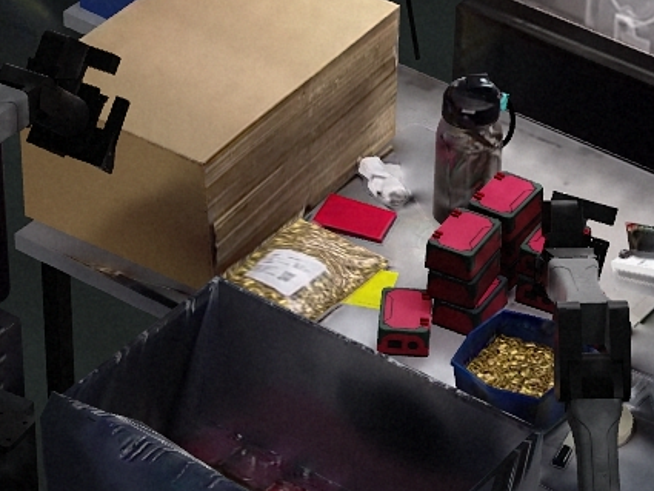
How far away does the red flat block at column 370, row 216 sit from the point where this was shot in metres?

~4.28 metres

What is the Euclidean distance between the yellow sheet at column 368, row 299 and the red flat block at column 370, row 216 in metres?

~0.19 metres

Between the surface at column 36, row 82 and the surface at column 277, row 437, what's the distance in metres?

~0.65 metres

From where this photo was taken, how far away is the surface at column 277, row 437 in metres?

~4.07 metres

